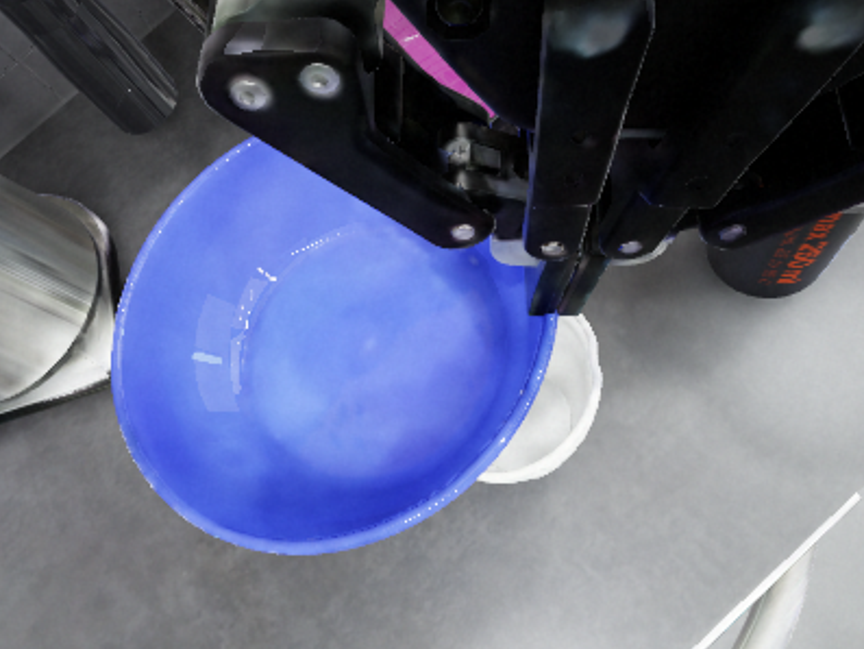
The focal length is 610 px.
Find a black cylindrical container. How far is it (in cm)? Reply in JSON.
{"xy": [122, 70], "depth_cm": 43.2}
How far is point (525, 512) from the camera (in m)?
0.328
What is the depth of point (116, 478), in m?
0.391
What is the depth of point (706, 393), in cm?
32.6
